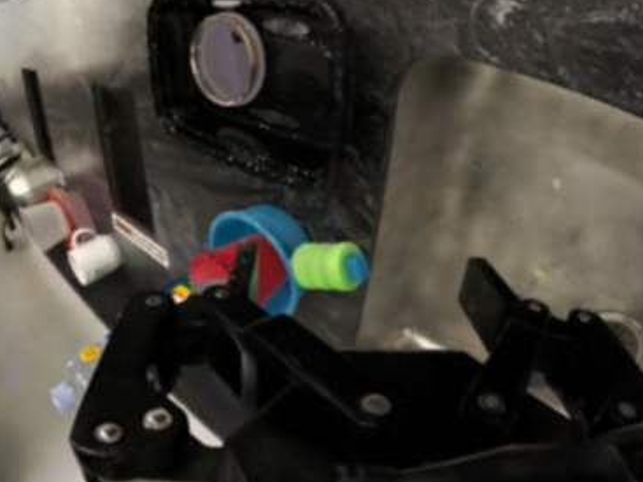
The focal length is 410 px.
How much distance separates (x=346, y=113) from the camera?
0.826ft

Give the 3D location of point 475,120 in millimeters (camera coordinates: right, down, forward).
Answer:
(158, -120, 385)

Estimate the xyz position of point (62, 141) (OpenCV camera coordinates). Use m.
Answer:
(-0.541, -0.214, 0.727)

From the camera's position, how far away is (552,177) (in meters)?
0.361

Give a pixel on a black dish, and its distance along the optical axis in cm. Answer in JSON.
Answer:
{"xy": [293, 86], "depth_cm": 32.4}

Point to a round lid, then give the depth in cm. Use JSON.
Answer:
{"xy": [219, 55], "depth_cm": 34.4}

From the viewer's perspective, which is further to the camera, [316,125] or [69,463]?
[69,463]

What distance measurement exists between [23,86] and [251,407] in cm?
107.5

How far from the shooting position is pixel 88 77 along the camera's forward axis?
54.1cm

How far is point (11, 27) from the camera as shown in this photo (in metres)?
0.700

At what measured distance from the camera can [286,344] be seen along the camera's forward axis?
89 millimetres

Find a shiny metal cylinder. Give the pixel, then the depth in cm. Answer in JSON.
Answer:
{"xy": [32, 174], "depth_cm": 79.8}

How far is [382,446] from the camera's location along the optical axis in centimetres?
7.1

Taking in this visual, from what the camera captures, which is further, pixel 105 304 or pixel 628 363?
pixel 105 304

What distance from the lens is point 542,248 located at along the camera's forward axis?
0.398 metres

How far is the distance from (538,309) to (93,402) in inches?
5.02

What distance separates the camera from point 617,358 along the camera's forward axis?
0.314 feet

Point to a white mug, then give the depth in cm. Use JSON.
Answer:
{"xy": [98, 251], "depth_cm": 70.9}

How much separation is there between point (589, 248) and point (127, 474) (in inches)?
17.13

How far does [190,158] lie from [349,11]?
0.896ft

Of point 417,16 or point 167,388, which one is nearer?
point 167,388
